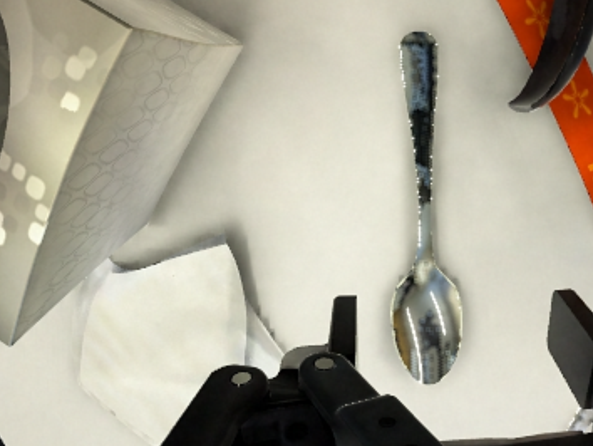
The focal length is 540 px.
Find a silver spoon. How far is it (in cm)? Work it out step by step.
Position in the image: (431, 331)
Edge pixels: (426, 31), (426, 383)
Apparent size = 383 - 31 = 352 px
Real size ≈ 17.8 cm
Depth = focal length × real size / apparent size = 540 × 17.8 / 352 = 27.3 cm
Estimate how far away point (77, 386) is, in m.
0.308
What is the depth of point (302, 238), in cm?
27.3
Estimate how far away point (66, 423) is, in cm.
31.9
